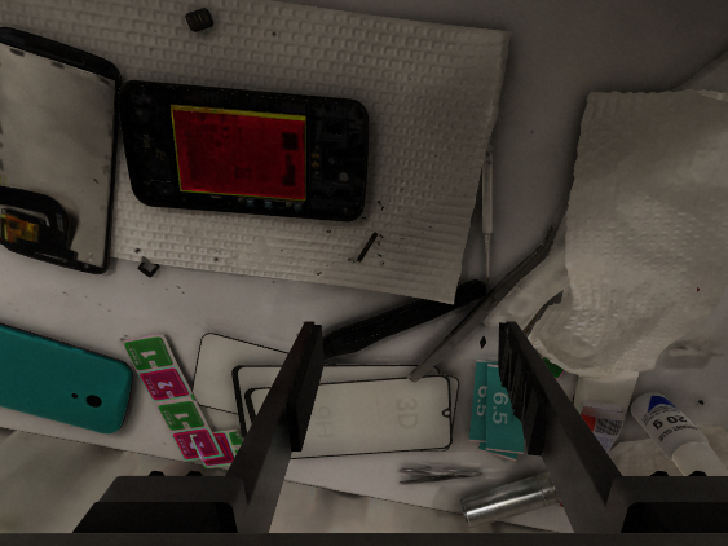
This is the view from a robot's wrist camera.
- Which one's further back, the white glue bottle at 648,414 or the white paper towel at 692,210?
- Of the white glue bottle at 648,414 and the white paper towel at 692,210, the more distant from the viewpoint is the white glue bottle.
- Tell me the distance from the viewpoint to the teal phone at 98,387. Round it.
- The distance between the lens and the teal phone at 98,387 is 12 inches.
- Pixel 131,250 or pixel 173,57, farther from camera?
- Of pixel 131,250 and pixel 173,57, the one sitting further away is pixel 131,250.
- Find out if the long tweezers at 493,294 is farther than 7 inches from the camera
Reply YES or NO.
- YES
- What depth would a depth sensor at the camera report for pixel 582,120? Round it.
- The camera sees pixel 582,120 at a depth of 9 inches.
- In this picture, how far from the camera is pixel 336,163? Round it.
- The distance between the lens and pixel 336,163 is 10 inches.
